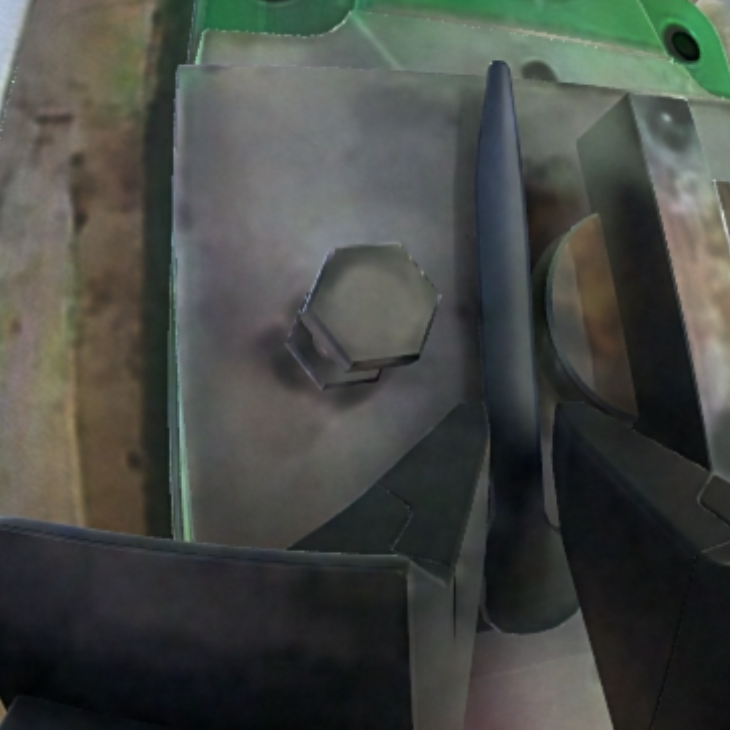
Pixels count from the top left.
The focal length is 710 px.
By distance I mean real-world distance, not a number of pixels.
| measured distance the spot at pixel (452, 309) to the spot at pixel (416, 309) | 2.8 centimetres |
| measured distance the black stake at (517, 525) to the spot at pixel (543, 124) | 7.6 centimetres |
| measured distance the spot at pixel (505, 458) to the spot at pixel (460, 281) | 3.1 centimetres |
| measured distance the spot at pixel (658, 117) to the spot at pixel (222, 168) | 7.3 centimetres |
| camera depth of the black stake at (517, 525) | 10.6 centimetres |
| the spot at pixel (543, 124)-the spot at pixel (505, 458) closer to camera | the spot at pixel (505, 458) |
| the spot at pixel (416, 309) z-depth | 9.0 centimetres |
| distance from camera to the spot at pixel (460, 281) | 11.8 centimetres |
